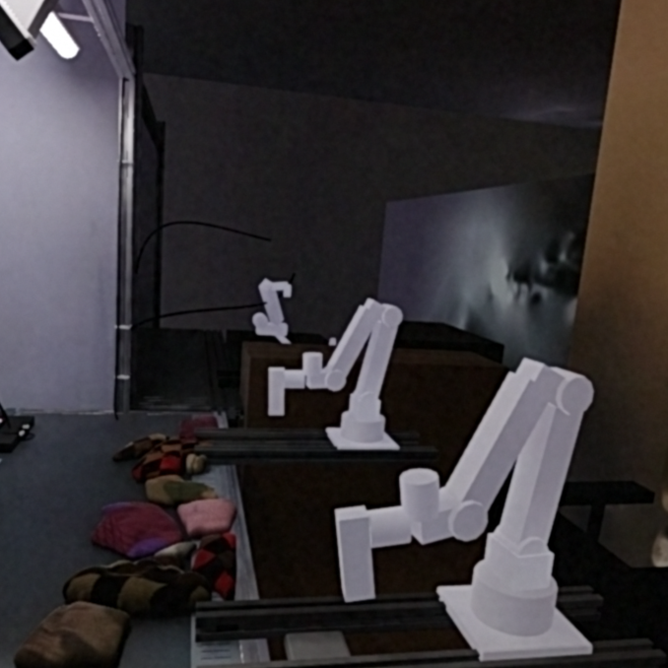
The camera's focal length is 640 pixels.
**From where the camera sits, does the plum ankle sock at [149, 528] lie nearer than the spot at [139, 466]?
a) Yes
b) No**
a

**If I'm looking through this camera, how far away is the spot at [43, 59]?
a) 6.3m
b) 3.8m
c) 1.3m
d) 2.3m**
c

**which of the folded brown sock at [88, 634] and the pink sock at [195, 523] does the camera see from farther away
a) the pink sock
b) the folded brown sock**
a

